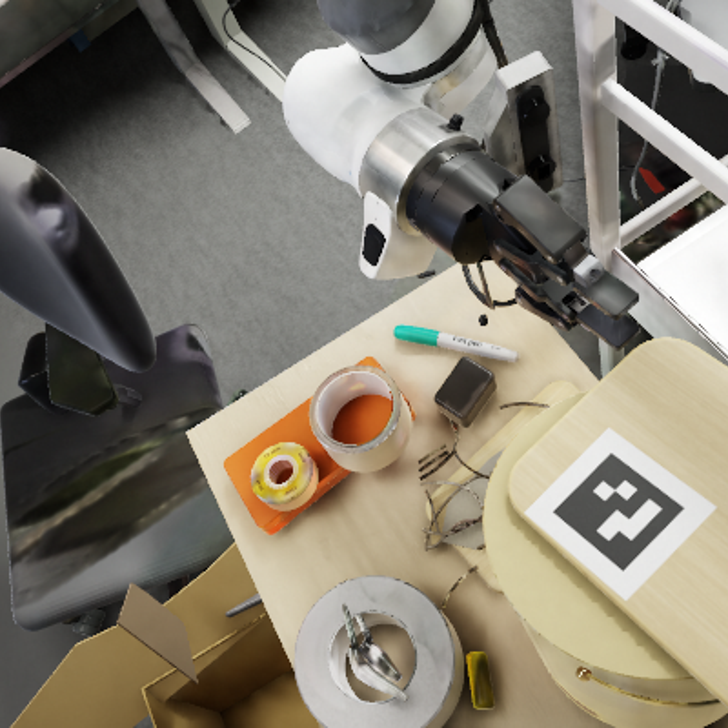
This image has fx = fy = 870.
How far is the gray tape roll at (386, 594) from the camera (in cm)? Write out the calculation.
Real span ≈ 14.8 cm
Edges: (294, 651), (461, 651)
Span in pixels = 461 - 294 = 167 px
Distance = focal length × real span / span in pixels = 870 × 14.8 / 167 = 77.1 cm
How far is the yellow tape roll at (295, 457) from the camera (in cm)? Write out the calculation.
Real span ≈ 6.6 cm
Edges: (262, 500), (309, 453)
Span in pixels = √((309 - 262)² + (500 - 453)²) = 66 px
Distance = focal length × real span / span in pixels = 870 × 6.6 / 66 = 87.0 cm
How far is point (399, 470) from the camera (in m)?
0.882
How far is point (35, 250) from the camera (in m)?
1.265
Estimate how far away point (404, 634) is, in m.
0.805
